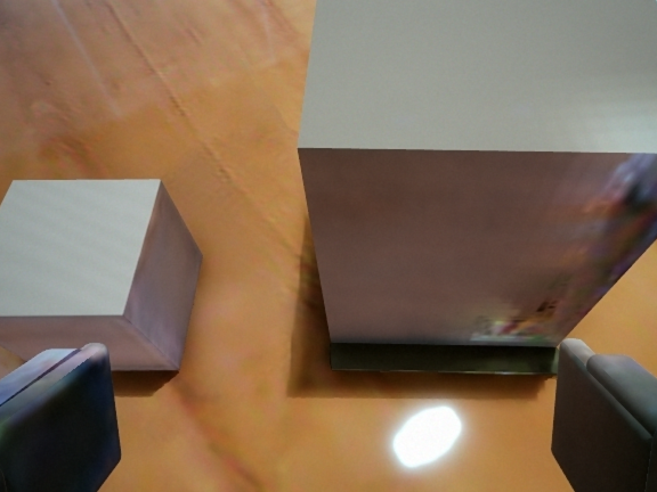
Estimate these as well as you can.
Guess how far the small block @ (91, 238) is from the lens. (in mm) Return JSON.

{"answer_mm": 184}

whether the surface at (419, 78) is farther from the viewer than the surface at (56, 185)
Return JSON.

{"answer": false}

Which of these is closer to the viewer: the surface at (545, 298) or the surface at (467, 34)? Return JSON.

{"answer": "surface at (467, 34)"}

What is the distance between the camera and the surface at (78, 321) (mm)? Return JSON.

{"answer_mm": 172}

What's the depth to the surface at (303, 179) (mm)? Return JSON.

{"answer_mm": 122}

